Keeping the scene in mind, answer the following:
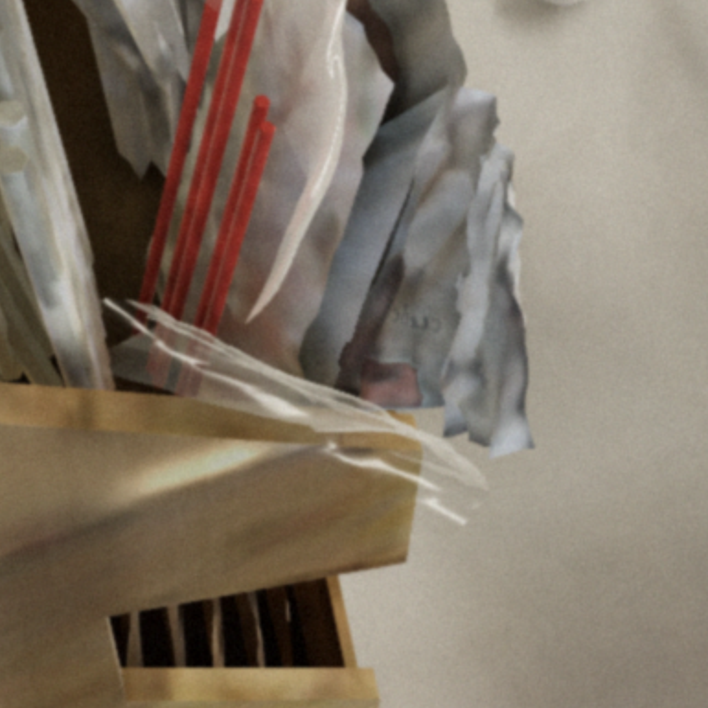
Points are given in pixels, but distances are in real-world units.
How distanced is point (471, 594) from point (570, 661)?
0.039 meters

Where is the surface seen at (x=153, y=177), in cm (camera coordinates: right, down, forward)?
(-4.3, -3.8, 45.0)

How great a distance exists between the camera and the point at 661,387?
0.739 metres

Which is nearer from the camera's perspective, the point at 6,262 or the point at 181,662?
the point at 6,262

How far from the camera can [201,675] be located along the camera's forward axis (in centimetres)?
46.7

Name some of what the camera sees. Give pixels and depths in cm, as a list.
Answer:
- red stirrer [159,236]: 39.4 cm

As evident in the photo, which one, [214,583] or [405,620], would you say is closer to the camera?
[214,583]

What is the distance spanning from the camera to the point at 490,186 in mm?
312

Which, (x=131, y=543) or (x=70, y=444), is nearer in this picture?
(x=70, y=444)

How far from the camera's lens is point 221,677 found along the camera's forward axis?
0.469 meters

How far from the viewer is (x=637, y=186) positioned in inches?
30.72

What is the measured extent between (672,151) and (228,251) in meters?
0.457

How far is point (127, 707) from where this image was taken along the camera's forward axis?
0.458 metres

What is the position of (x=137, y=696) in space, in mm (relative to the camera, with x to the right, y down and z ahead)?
(-47, 74, 456)

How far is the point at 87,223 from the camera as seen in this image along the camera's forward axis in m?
0.443

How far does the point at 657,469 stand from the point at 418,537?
0.087 m

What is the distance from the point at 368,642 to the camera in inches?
27.08

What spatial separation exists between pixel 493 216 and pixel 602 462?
422 millimetres
